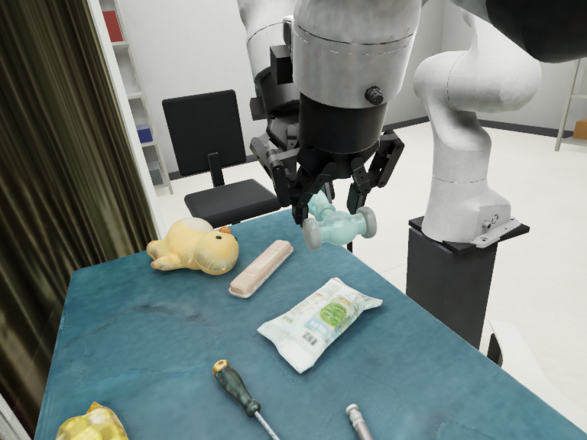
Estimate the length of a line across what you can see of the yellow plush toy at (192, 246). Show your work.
True span ≈ 11.9 cm
Opposite edges: (190, 268), (195, 217)
Span in the image = sqrt((195 - 190)^2 + (268 - 217)^2) = 51 px
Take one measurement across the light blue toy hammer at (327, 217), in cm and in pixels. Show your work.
True span ≈ 7.4 cm
Opposite edges: (302, 223), (372, 209)
Span in the image = sqrt((372 - 302)^2 + (223 - 209)^2) = 71 px
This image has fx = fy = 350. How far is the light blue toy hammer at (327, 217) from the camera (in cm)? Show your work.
Depth = focal length * true span / span in the image = 350 * 7.4 / 71 = 36.5 cm
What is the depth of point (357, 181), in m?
0.35
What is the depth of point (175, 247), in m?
0.77
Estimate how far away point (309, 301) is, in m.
0.59
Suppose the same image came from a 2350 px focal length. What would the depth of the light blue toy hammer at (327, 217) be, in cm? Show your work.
Depth = focal length * true span / span in the image = 2350 * 7.4 / 71 = 244.9 cm
